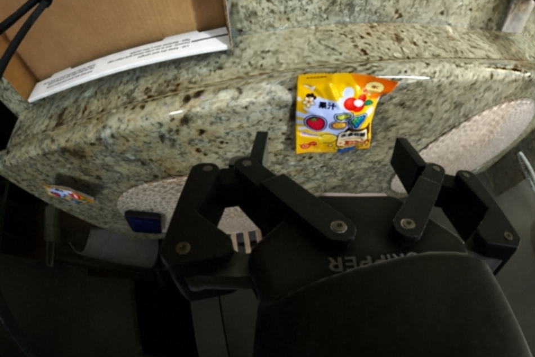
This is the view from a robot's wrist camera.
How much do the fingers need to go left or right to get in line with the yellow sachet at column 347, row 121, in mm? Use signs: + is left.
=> -24
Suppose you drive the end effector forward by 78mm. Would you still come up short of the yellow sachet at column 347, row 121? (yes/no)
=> no
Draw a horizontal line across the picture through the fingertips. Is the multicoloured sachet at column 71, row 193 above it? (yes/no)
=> no
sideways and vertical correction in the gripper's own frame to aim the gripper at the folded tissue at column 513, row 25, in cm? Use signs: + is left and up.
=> (-36.7, 14.3)
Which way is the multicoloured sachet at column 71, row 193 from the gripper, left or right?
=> left
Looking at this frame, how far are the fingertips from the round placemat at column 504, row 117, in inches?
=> 15.5
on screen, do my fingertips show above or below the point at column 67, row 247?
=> above
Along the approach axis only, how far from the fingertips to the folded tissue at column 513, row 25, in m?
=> 0.189
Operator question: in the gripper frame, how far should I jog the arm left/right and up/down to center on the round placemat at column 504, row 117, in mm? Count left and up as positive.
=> (-358, -27)
